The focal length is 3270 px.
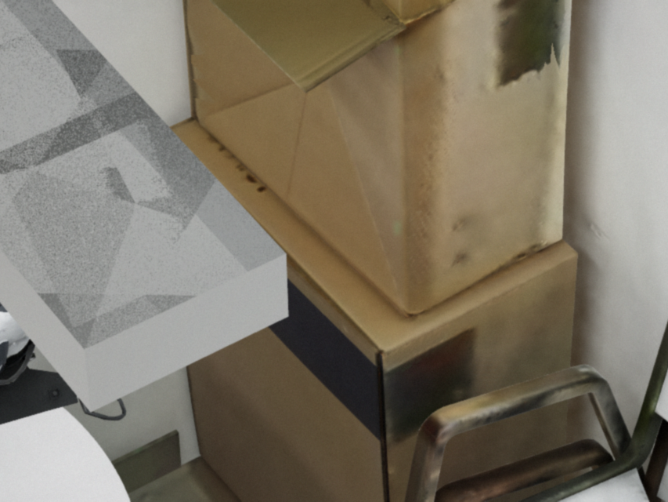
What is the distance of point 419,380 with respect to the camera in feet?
14.82

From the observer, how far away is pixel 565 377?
14.443 ft

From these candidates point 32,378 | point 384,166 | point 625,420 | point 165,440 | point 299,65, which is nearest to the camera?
point 32,378

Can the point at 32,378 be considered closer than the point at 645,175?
Yes

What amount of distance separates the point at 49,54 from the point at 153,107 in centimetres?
279.4

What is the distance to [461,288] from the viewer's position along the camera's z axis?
4.50m

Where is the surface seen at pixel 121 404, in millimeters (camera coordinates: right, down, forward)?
(-238, 172, 3669)

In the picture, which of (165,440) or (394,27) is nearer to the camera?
(394,27)

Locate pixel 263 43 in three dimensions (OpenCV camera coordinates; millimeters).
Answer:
(-88, -259, 4079)

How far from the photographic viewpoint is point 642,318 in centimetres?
462.5

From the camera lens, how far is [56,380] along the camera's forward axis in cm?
363.8

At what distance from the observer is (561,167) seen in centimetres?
447.5

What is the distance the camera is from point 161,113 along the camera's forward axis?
4759 millimetres

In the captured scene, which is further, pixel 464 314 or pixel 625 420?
pixel 625 420

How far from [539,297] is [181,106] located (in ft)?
2.02

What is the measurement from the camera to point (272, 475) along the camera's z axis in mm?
5040

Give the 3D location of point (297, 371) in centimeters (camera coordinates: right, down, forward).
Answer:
(-5.3, 17.3, 471.1)

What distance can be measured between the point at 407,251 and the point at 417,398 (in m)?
0.26

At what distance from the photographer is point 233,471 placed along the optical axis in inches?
204.49

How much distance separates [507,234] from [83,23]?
0.66 meters

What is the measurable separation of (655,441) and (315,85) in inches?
34.30

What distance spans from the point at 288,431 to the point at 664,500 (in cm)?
56.7

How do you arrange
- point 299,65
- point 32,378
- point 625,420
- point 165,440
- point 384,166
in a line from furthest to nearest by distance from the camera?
point 165,440
point 625,420
point 384,166
point 299,65
point 32,378
